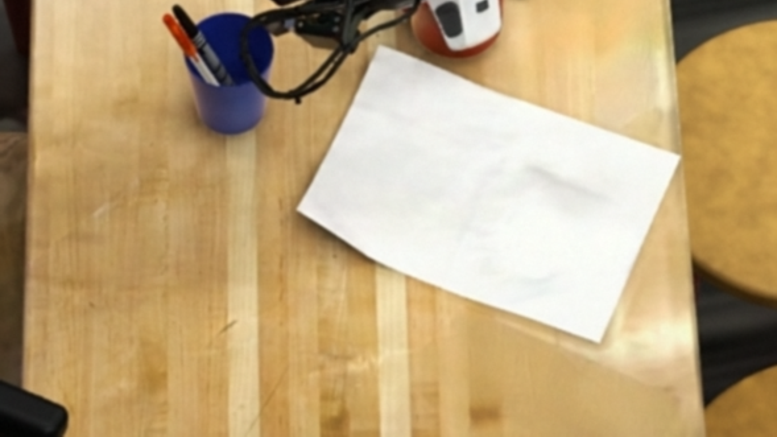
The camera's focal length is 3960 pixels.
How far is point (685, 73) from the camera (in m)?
4.018
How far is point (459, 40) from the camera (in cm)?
338.6
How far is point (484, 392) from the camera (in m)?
3.437
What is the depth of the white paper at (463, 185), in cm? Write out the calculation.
Real size ≈ 29.3 cm
Edge pixels: (335, 138), (638, 250)
Size in pixels = sqrt((638 - 335)^2 + (250 - 138)^2) = 323 px
Depth = focal length * real size / size in pixels = 3960 * 29.3 / 323 = 359.2 cm
